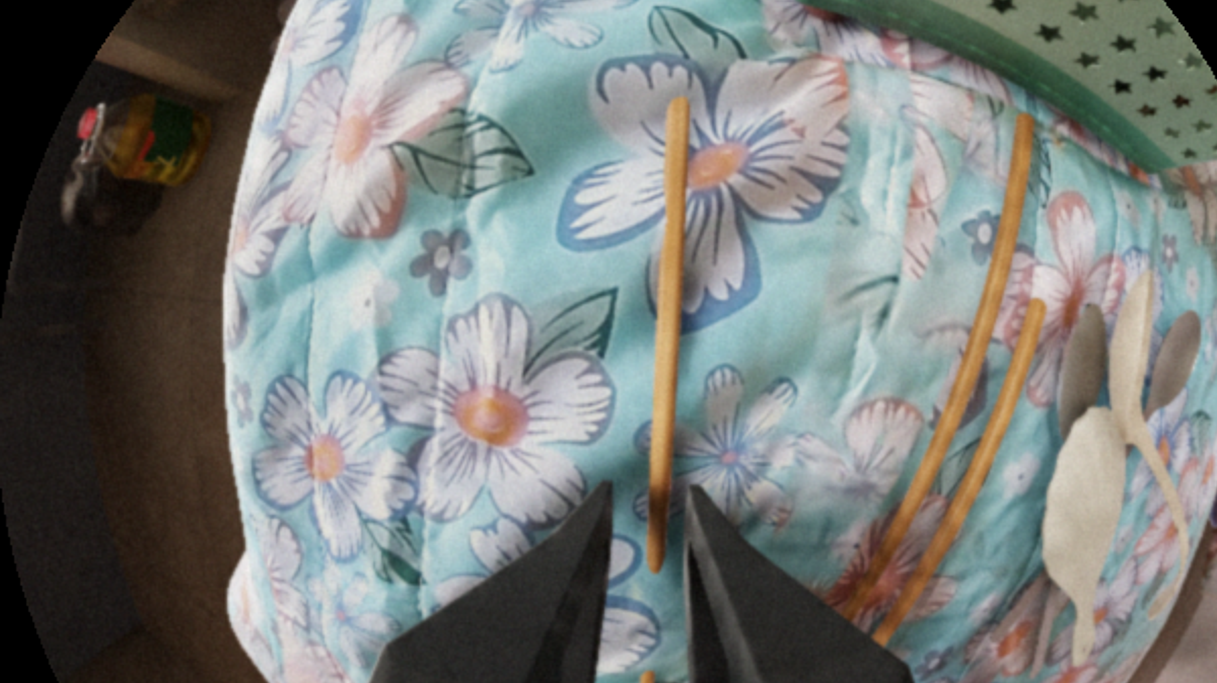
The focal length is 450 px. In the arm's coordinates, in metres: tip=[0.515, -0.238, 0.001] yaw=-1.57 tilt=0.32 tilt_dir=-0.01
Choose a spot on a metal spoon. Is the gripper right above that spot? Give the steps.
Metal spoon: pixel (1076, 400)
Spot straight below the gripper: (649, 493)
Gap right in the picture ≈ 0.158 m
Gap up in the picture ≈ 0.034 m
Picture right, in the arm's axes = (cos(yaw), sin(yaw)) = (cos(-1.57), sin(-1.57)) = (0.001, -1.000)
Picture up, in the arm's axes = (-sin(yaw), cos(yaw)) = (1.000, 0.001)
Move = gap right * picture right + gap up * picture up = 0.158 * (0.001, -1.000) + 0.034 * (1.000, 0.001) = (0.034, -0.158) m
Goal = tip + move = (0.515, -0.238) + (0.034, -0.158) = (0.549, -0.396) m
Distance to move = sqrt(0.034^2 + (-0.158)^2) = 0.162 m
Lined up (within 0.02 m)? 0.162 >= 0.02, so no
